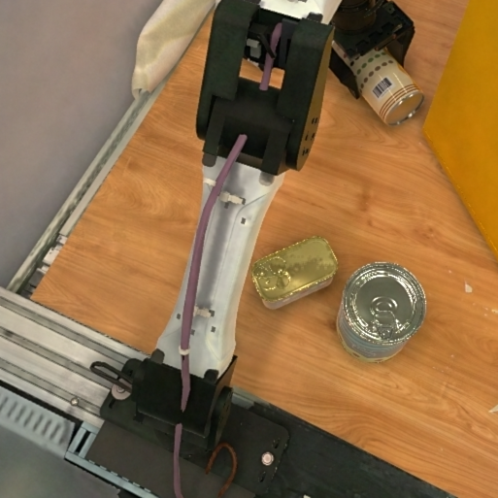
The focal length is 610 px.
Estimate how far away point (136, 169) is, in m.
0.804
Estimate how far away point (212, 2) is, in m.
0.920
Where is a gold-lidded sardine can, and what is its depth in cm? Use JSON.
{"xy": [298, 271], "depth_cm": 69.9}
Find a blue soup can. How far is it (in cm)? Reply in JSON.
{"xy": [368, 320], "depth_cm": 61.6}
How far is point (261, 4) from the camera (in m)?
0.475
